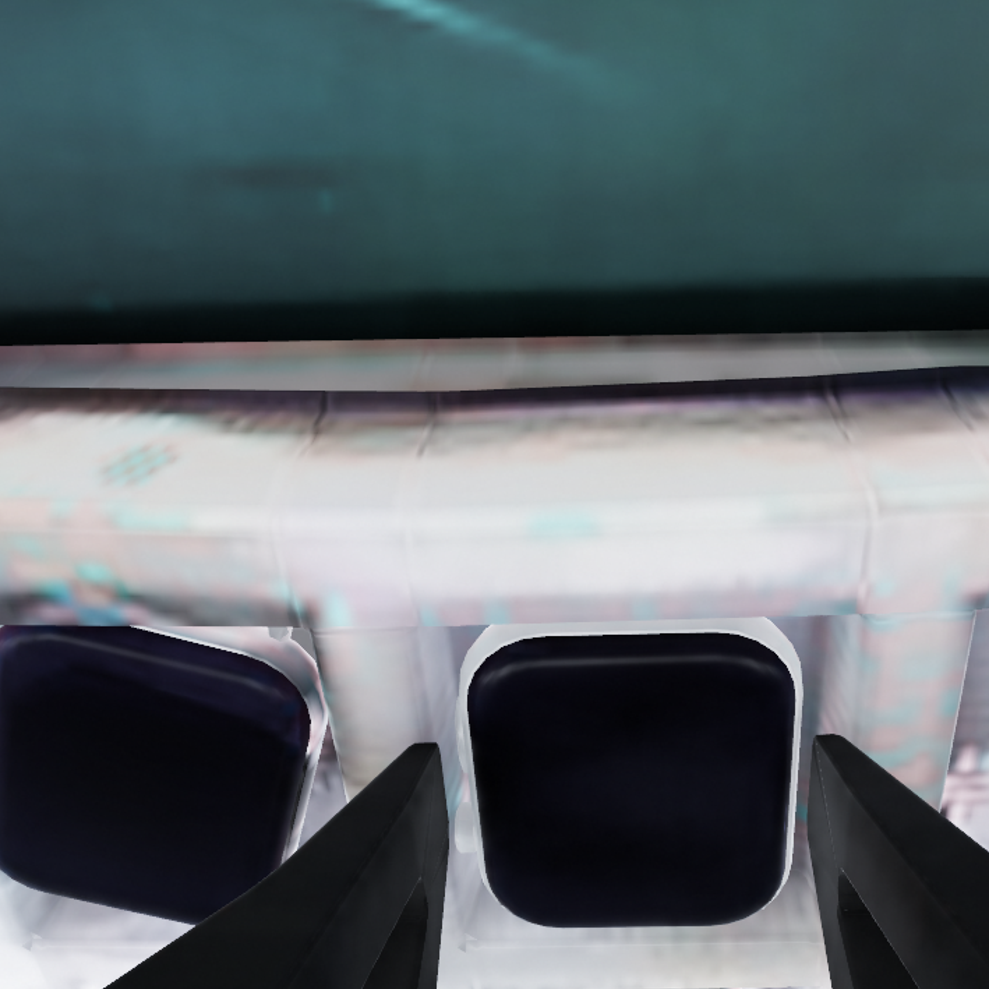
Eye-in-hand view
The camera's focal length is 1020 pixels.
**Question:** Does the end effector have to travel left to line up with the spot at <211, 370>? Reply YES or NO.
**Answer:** YES

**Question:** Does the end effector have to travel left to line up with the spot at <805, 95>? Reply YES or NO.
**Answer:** NO

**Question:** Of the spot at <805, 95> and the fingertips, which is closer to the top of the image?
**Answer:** the spot at <805, 95>

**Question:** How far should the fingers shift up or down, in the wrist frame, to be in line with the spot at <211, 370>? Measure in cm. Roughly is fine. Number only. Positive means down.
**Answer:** -3

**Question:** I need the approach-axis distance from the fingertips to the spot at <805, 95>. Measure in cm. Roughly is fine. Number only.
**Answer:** 5

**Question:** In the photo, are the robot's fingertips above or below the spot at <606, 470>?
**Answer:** below

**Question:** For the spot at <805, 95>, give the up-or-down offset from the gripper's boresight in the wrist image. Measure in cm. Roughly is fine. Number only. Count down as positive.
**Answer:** -7

